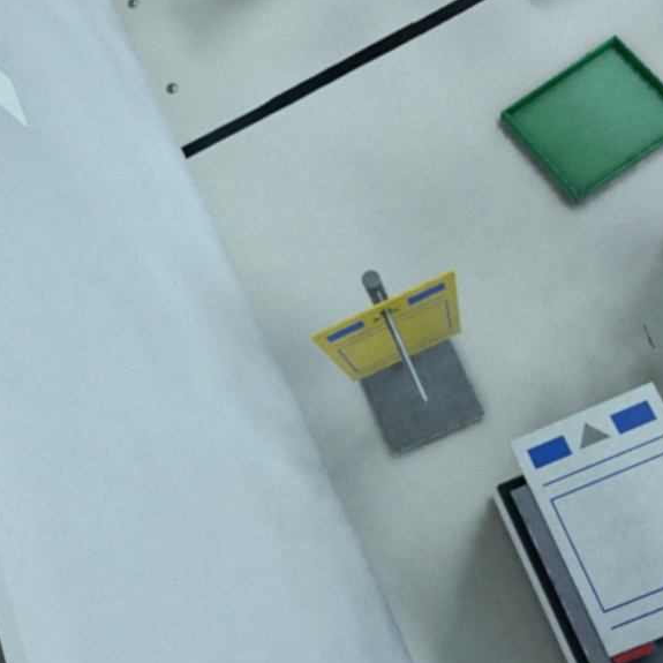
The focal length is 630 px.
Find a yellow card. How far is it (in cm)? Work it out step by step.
Pixel: (370, 344)
Edge pixels: (331, 359), (457, 300)
Apparent size = sqrt((457 - 331)**2 + (359 - 300)**2) = 139 px
Real size ~ 10.0 cm
Depth = focal length * real size / apparent size = 630 * 10.0 / 139 = 45.3 cm
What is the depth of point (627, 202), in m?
0.600
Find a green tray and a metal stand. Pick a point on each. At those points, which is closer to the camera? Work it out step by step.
Green tray: at (572, 137), depth ~ 62.1 cm
Metal stand: at (421, 387), depth ~ 38.7 cm
Depths: 38.7 < 62.1
Closer: metal stand
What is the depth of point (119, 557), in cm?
19.6
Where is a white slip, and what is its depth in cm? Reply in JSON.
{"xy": [628, 526], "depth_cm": 39.2}
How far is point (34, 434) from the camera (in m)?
0.185
